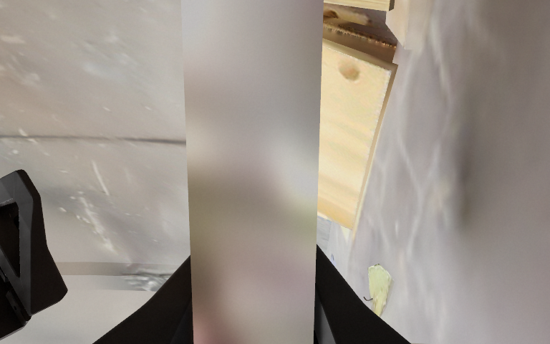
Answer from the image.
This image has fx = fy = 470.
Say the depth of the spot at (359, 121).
about 736 millimeters
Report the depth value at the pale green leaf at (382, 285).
about 727 millimeters
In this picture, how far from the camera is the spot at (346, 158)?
about 823 millimeters
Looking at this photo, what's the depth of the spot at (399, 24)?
about 580 millimeters
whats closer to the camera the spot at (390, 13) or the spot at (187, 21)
the spot at (187, 21)
